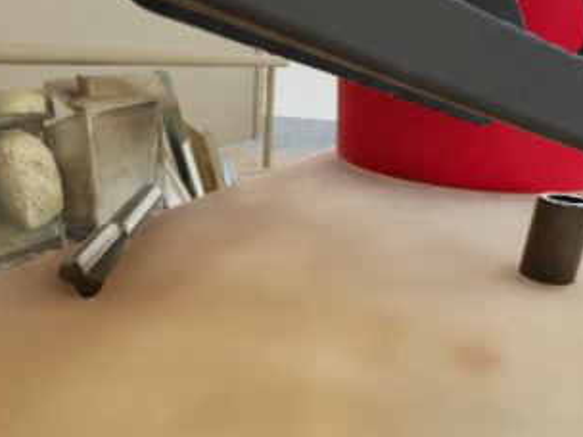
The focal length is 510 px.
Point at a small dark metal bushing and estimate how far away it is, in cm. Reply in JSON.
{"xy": [574, 215], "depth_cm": 8.6}
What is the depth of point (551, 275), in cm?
9.1
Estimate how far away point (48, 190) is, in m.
1.714
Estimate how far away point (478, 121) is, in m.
0.105
